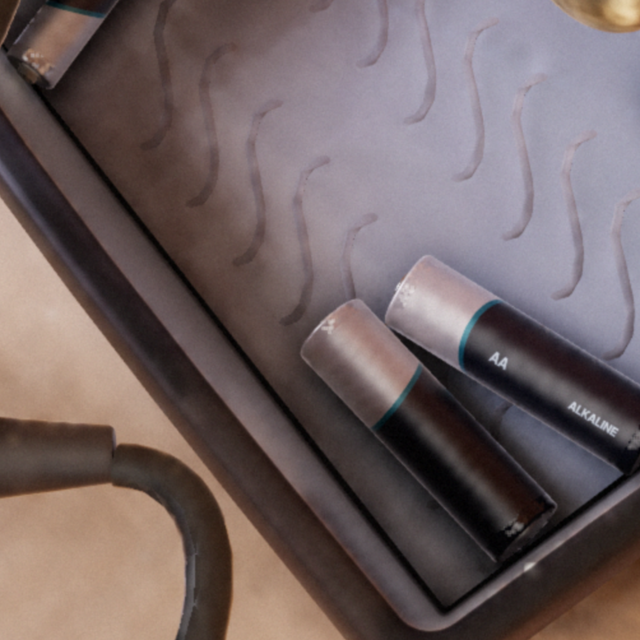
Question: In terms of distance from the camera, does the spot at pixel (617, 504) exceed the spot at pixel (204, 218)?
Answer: no

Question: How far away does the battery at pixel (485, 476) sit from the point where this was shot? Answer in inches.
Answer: approx. 17.4 inches

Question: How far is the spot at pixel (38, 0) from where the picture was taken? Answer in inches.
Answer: approx. 19.2 inches

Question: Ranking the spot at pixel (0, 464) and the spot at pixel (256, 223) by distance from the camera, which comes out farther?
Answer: the spot at pixel (256, 223)

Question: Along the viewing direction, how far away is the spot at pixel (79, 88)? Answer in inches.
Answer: approx. 19.0 inches

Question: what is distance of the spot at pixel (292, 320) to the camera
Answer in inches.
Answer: approx. 18.4 inches

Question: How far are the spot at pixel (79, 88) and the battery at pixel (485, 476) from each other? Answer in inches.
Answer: approx. 4.2 inches

